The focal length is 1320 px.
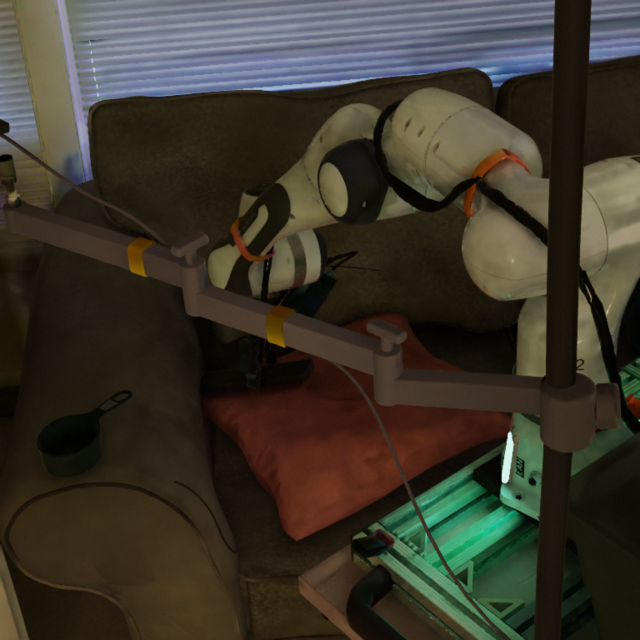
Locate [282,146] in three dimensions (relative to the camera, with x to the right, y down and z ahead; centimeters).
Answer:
(-6.7, -30.8, 233.3)

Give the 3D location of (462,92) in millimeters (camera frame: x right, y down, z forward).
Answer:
(256, -409, 2372)

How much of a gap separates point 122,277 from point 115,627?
69.1 centimetres

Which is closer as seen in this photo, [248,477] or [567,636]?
[567,636]

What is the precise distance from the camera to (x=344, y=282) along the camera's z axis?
2.36 metres

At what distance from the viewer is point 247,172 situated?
2.33 metres

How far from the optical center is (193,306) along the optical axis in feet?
4.04

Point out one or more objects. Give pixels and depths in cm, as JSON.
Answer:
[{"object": "dark rectangular bar", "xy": [277, 378], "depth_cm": 218.4}]

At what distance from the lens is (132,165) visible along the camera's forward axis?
2.34 metres

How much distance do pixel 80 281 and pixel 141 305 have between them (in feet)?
0.40

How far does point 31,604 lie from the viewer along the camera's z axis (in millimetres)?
2531

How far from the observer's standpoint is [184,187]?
2.33m

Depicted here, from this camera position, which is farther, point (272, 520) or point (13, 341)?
point (13, 341)

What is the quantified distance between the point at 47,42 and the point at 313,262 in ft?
2.86

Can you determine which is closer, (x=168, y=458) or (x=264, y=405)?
(x=168, y=458)

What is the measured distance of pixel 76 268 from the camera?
227.3 centimetres

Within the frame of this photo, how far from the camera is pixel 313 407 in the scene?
83.96 inches

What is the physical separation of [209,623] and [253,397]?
38.3 cm
